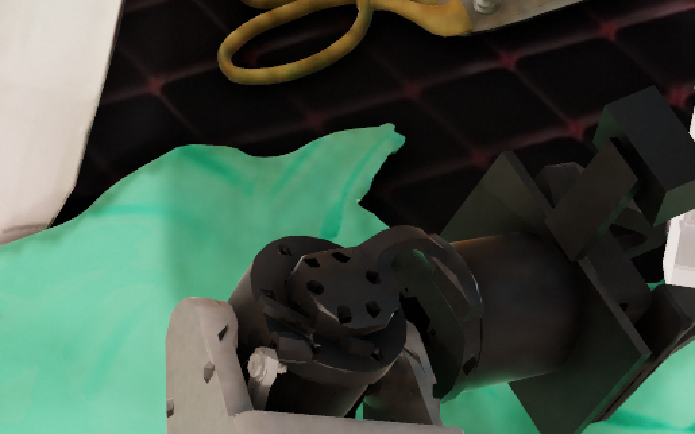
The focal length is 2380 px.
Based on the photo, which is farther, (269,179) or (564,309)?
(269,179)

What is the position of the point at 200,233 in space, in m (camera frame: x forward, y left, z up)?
(1.068, 0.066, -0.008)

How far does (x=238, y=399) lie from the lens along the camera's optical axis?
2.628ft

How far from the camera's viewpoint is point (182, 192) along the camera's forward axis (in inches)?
42.40

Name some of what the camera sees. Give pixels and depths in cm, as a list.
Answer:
- gold-handled scissors (477, 16): 109.6 cm

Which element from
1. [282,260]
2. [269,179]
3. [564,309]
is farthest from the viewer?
[269,179]

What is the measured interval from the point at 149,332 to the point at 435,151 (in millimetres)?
153

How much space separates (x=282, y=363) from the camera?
0.812 meters

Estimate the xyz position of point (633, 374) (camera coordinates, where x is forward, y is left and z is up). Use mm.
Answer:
(903, -109, -60)

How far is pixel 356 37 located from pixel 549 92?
93 mm

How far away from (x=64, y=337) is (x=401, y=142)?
175 mm

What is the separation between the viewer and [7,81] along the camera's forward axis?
1113mm

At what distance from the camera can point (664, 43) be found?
42.72 inches

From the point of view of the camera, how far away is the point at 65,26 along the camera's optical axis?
3.632ft

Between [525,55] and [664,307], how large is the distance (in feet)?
0.694

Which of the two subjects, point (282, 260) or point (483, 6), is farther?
point (483, 6)

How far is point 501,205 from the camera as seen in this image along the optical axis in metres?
0.938

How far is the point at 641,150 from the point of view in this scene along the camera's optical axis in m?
0.865
